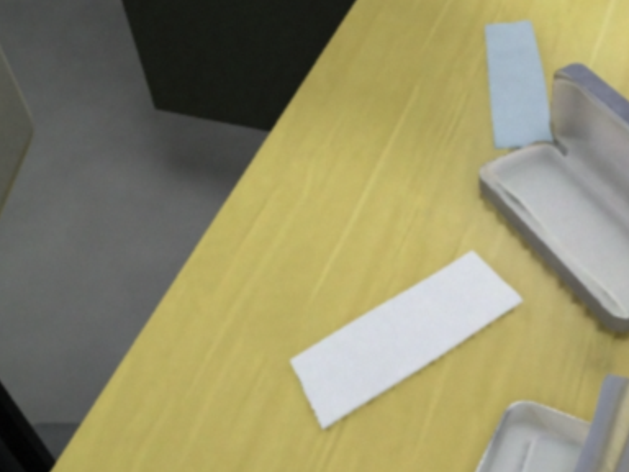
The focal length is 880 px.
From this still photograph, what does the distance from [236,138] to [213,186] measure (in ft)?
0.461

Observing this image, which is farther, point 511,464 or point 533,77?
point 533,77

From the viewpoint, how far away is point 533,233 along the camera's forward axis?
22.05 inches

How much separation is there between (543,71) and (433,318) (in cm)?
25.8

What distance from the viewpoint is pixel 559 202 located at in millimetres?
597

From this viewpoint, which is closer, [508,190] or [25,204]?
[508,190]

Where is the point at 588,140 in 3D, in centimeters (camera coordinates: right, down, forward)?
(19.0, -6.6, 60.4)

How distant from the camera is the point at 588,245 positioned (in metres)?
0.568

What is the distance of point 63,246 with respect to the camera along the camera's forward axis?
1661 millimetres

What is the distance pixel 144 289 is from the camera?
1569mm

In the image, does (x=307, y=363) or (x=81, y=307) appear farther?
(x=81, y=307)

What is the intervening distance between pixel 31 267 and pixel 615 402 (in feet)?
4.587

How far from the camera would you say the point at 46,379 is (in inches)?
57.38

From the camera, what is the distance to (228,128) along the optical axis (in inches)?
72.60

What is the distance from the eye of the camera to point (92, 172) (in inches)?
70.60

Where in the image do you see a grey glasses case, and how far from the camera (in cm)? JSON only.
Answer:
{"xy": [585, 213], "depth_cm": 58.7}

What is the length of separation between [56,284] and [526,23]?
1.109 metres

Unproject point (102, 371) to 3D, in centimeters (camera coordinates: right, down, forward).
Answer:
(-35.1, 22.4, 145.7)
